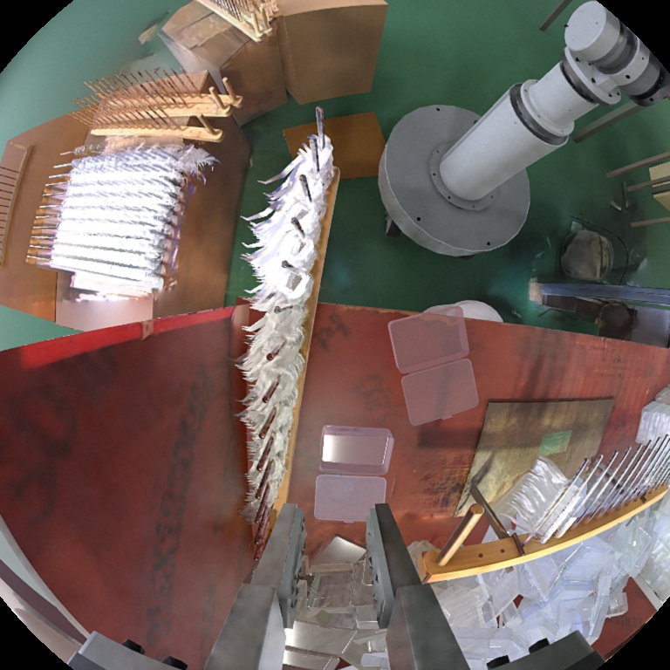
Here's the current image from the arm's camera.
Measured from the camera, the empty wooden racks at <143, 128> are 52.6 centimetres away.
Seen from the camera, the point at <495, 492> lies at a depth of 36.1 centimetres.
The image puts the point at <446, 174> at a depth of 74.2 centimetres.
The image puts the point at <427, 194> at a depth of 79.6 centimetres.
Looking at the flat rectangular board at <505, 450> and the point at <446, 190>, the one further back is the point at <446, 190>.
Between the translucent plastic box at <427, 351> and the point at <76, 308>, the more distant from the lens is the point at <76, 308>.
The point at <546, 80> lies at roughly 27.5 centimetres from the camera.
